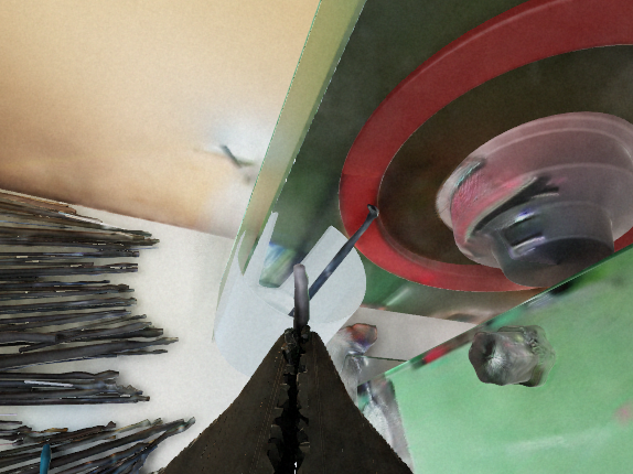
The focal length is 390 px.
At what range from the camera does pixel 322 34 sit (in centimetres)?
14.7

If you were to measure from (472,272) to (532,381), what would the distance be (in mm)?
182

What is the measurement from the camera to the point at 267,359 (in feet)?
0.249

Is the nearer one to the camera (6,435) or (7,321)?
(6,435)

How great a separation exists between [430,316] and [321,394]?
1.322ft

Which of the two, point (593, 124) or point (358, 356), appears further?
point (358, 356)

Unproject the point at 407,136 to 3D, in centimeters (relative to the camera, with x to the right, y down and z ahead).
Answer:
(5.1, -5.6, 21.5)

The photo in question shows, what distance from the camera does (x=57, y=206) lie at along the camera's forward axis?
13.72 inches

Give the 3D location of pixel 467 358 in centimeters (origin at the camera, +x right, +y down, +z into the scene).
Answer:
(8.6, 7.0, 21.6)

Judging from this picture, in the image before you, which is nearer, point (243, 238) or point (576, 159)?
point (576, 159)

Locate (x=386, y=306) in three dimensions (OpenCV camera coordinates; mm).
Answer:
(76, 76, 414)

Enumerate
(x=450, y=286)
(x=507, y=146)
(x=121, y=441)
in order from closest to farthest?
(x=507, y=146), (x=121, y=441), (x=450, y=286)

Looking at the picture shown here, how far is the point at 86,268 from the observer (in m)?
0.326

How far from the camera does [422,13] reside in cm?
16.6

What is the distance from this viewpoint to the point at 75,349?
0.947 ft

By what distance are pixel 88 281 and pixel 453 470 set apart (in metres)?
0.303

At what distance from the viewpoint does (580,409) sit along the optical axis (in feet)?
0.493

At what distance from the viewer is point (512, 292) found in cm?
38.9

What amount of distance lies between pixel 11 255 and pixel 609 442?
39.8 cm

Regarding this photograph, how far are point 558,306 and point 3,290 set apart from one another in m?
0.368

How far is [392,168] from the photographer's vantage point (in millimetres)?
241

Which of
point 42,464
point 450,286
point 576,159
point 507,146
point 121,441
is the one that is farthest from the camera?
point 450,286

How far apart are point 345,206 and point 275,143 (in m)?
0.079
